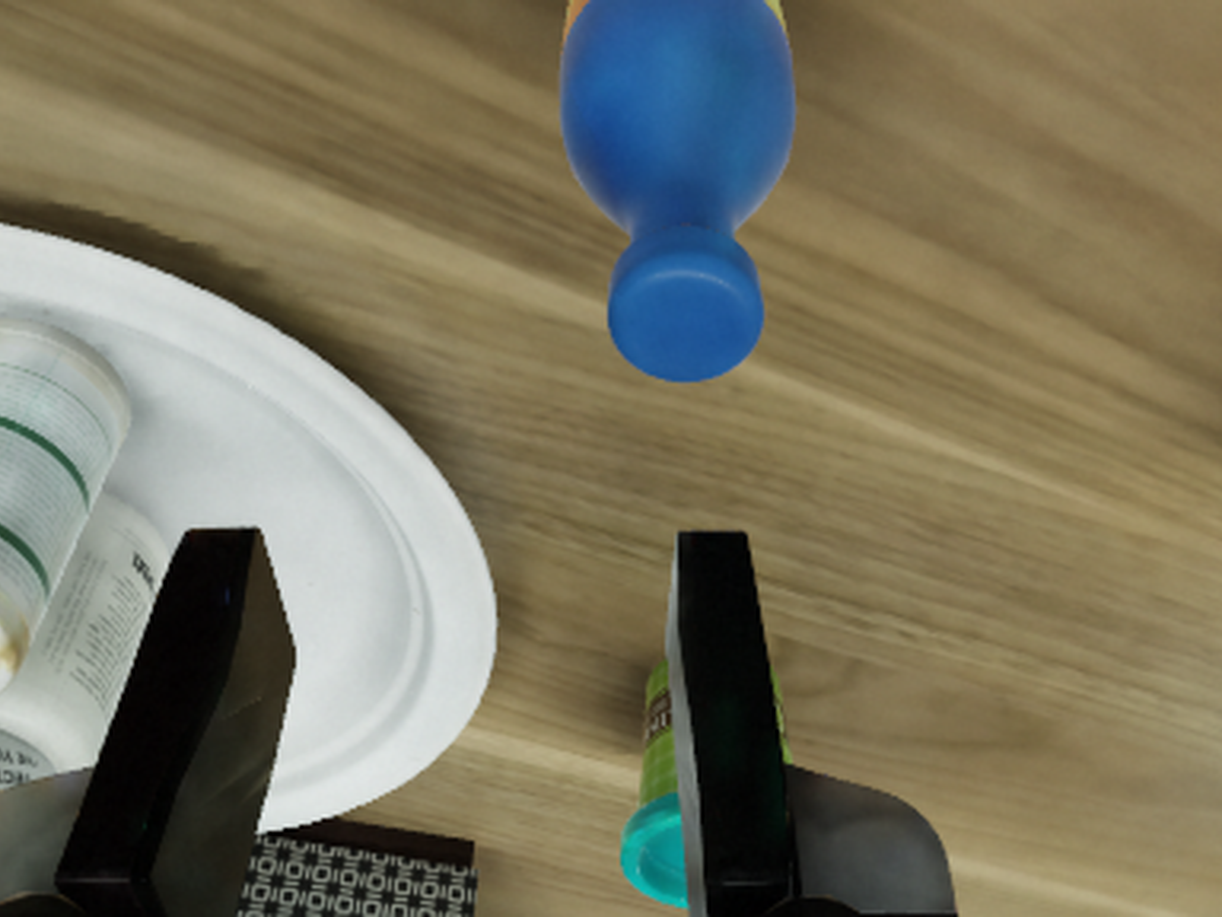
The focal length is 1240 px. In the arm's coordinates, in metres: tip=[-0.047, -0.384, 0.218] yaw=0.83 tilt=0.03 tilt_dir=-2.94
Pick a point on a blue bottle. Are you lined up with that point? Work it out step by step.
Blue bottle: at (711, 157)
Where the gripper would land: (552, 22)
Error right in the image ≈ 0.024 m
Error up in the image ≈ 0.019 m, after correcting for the viewing angle (in raw pixels, the point is below the landing spot)
Image right, in the arm's axes = (cos(yaw), sin(yaw)) = (cos(0.83), sin(0.83)) = (0.675, 0.738)
Image up, in the arm's axes = (-sin(yaw), cos(yaw)) = (-0.738, 0.675)
Move = error right × image right + error up × image up = 0.024 × (0.675, 0.738) + 0.019 × (-0.738, 0.675) = (0.002, 0.031) m
New position = tip + move = (-0.047, -0.384) + (0.002, 0.031) = (-0.045, -0.353) m
Distance to move = √(0.002² + 0.031²) = 0.031 m
Lined up (within 0.02 m)? 0.031 ≥ 0.02, so no
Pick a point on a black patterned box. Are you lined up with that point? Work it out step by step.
Black patterned box: at (348, 838)
Where the gripper would land: (552, 22)
Error right in the image ≈ -0.074 m
Error up in the image ≈ -0.268 m
Image right, in the arm's axes = (cos(yaw), sin(yaw)) = (cos(0.83), sin(0.83)) = (0.675, 0.738)
Image up, in the arm's axes = (-sin(yaw), cos(yaw)) = (-0.738, 0.675)
Move = error right × image right + error up × image up = -0.074 × (0.675, 0.738) + (-0.268) × (-0.738, 0.675) = (0.148, -0.236) m
New position = tip + move = (-0.047, -0.384) + (0.148, -0.236) = (0.101, -0.620) m
Distance to move = √(0.148² + (-0.236)²) = 0.279 m
Lined up (within 0.02 m)? 0.279 ≥ 0.02, so no
